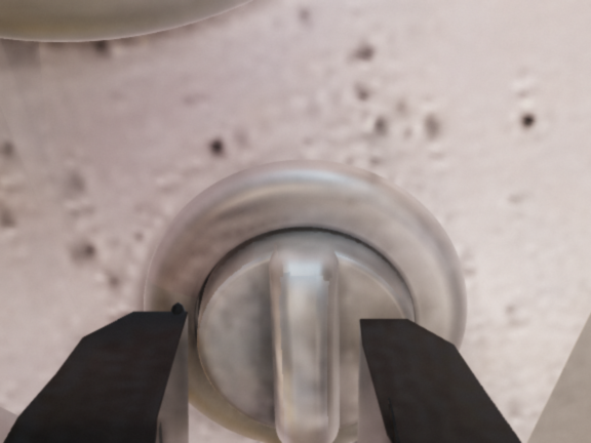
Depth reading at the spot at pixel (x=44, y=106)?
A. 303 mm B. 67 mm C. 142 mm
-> C
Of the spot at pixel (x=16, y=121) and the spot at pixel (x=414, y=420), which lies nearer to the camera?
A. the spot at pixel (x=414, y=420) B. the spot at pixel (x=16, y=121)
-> A
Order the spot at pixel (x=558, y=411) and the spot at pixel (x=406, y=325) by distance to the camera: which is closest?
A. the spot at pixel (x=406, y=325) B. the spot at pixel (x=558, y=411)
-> A
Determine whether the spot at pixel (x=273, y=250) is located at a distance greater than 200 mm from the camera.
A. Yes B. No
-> B
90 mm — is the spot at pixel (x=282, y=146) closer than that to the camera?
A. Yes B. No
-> B
